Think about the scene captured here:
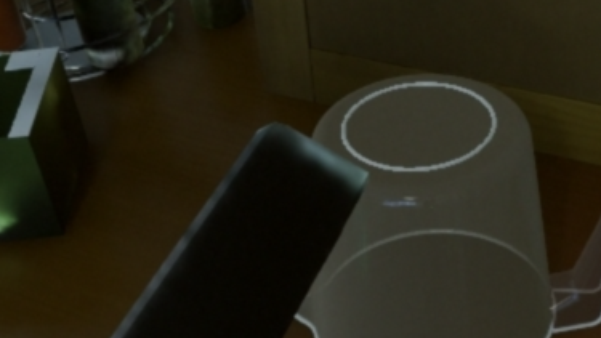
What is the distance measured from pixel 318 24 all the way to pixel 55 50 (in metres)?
0.171

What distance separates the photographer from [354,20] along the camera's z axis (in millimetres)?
701

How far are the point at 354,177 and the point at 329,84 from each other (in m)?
0.454

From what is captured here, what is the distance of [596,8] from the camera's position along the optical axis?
1.981 feet

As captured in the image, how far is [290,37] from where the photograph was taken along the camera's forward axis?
735mm

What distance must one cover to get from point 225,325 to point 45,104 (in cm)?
45.4

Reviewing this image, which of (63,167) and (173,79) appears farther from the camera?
(173,79)

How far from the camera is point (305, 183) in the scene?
281 mm

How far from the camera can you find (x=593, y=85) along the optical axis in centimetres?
63.0

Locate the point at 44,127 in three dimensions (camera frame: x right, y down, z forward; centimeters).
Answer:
(-15.4, -2.5, 66.2)

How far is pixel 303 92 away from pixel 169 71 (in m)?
0.122

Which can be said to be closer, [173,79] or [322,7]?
[322,7]

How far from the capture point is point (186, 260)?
0.253 m

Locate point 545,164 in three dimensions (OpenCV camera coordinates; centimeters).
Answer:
(15.4, -0.3, 66.5)

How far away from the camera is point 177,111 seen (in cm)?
77.3

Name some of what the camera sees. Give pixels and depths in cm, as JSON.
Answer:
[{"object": "open green box", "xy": [13, 133], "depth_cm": 63.2}, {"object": "wire spice rack", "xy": [76, 53], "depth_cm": 84.9}, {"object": "translucent container", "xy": [388, 298], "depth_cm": 49.8}]

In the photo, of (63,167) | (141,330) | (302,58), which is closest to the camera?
(141,330)

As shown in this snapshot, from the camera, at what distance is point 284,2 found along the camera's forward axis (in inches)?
28.41
